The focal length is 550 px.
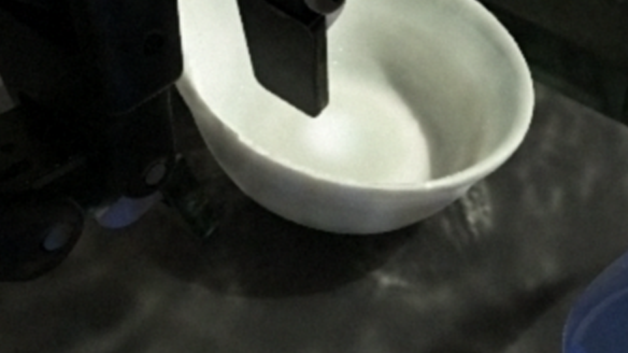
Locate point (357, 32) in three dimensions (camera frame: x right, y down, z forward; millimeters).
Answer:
(20, -59, 232)

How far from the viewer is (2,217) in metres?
0.078

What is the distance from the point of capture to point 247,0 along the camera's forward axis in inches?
5.19

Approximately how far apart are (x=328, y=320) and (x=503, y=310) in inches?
2.44

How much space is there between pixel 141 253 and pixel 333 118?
8.5 centimetres

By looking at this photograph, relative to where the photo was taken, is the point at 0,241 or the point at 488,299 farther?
the point at 488,299

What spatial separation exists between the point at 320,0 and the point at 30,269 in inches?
2.78

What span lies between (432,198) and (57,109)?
0.096 m

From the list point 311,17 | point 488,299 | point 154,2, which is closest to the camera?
point 154,2

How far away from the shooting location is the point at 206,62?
196 millimetres

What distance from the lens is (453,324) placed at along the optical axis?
176 millimetres

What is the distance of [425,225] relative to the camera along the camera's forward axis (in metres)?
0.201

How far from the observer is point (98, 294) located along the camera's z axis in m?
0.171

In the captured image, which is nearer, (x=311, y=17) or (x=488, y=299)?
(x=311, y=17)

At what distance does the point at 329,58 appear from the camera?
0.236 metres

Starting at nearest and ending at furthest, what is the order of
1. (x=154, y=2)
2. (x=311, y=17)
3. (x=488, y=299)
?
(x=154, y=2) < (x=311, y=17) < (x=488, y=299)

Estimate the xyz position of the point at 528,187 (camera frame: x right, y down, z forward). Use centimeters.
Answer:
(9.0, 0.5, 22.0)

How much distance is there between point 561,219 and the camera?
0.693 feet

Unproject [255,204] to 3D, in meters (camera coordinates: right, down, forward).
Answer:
(-0.019, 0.010, 0.198)

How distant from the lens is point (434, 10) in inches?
8.43

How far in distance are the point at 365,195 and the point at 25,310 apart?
0.101 metres
